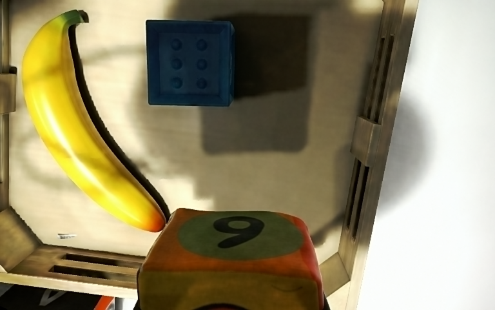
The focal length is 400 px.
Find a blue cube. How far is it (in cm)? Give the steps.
Location: (204, 52)
Edges: (188, 105), (190, 20)
Span in the image = sqrt((190 - 188)^2 + (105 - 20)^2) = 85 px
Physical span ≈ 5.4 cm
Distance from the camera = focal length * physical span / span in the image = 400 * 5.4 / 85 = 25.4 cm
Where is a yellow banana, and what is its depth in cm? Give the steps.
Location: (106, 183)
Edges: (40, 27), (119, 219)
Span in the image = sqrt((119 - 40)^2 + (219 - 27)^2) = 208 px
Physical span ≈ 15.0 cm
Distance from the camera = focal length * physical span / span in the image = 400 * 15.0 / 208 = 28.8 cm
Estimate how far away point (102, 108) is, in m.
0.322
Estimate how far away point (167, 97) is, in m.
0.268
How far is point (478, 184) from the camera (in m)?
0.332
